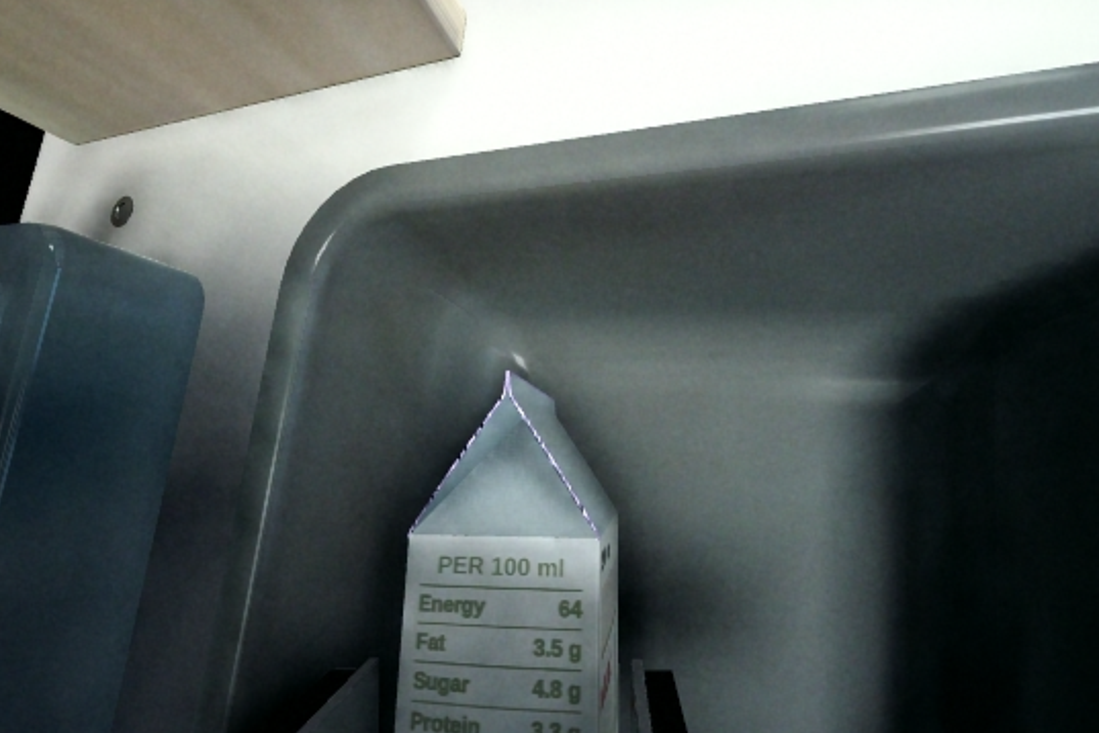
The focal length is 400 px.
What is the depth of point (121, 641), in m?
0.07
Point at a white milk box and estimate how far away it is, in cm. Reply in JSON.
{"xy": [500, 629], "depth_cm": 7.1}
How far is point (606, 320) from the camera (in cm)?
10.2
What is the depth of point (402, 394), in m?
0.09
